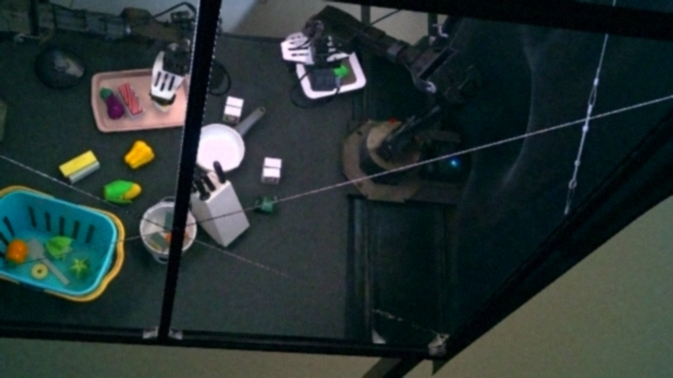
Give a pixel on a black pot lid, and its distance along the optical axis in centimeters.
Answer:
(55, 62), 217.3 centimeters

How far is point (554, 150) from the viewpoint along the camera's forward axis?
1616 mm

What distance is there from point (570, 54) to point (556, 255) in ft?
1.095

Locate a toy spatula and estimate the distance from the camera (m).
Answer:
(37, 251), 2.026 m

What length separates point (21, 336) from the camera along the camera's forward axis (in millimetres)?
1965

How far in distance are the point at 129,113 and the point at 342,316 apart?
0.647 m

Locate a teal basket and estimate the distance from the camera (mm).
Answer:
(19, 214), 1993 mm

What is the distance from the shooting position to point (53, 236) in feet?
6.708

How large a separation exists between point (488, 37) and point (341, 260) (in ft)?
1.895

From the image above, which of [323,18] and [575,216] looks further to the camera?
[323,18]

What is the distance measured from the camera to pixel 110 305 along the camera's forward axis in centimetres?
201.8

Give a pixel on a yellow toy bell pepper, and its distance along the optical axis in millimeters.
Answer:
[141,156], 2115 millimeters

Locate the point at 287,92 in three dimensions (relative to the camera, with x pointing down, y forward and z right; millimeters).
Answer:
(-226, 2295, -115)

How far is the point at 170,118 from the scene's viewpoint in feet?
7.241

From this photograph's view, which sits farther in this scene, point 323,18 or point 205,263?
point 205,263

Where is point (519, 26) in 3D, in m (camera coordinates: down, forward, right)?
(-0.314, 1.895, 0.355)

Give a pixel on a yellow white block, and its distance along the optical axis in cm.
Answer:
(82, 159), 209.4 cm

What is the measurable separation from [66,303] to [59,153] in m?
0.339

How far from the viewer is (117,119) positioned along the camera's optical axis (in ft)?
7.088

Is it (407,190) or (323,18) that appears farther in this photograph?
(407,190)

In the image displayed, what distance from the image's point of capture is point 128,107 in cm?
216.3

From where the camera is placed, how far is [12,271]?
2.002m
